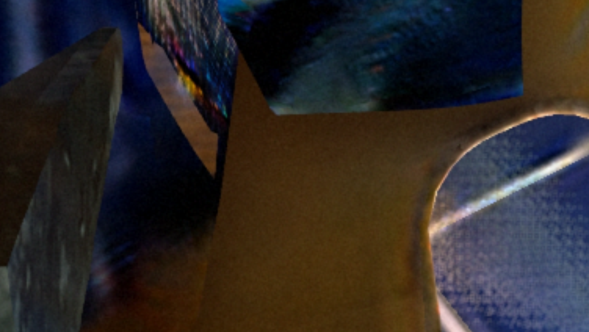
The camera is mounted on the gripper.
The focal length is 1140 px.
Input: depth of pixel (55, 166)
A. 2.2 inches
B. 1.4 inches
C. 3.7 inches
D. 0.8 inches
Output: C. 3.7 inches
Input: What distance is pixel (121, 282) from the camera at?
A. 14.8 inches
B. 7.1 inches
Output: B. 7.1 inches
Input: What depth would a depth sensor at the camera report for pixel (166, 326)?
A. 7.3 inches
B. 3.9 inches
Output: A. 7.3 inches
Input: Is pixel (368, 36) at less than 11 inches from the camera?
A. No
B. Yes
Output: B. Yes
Input: Measure the straight-line distance from pixel (368, 36) to pixel (411, 263).
A. 1.5 inches
B. 3.2 inches
C. 6.8 inches
D. 0.7 inches
Output: A. 1.5 inches
Input: So is pixel (525, 43) further from the camera than 16 inches, would you say?
A. Yes
B. No
Output: B. No
Input: Find the distance between pixel (523, 60) and the camera.
A. 7.8 inches
B. 4.5 inches
Output: A. 7.8 inches
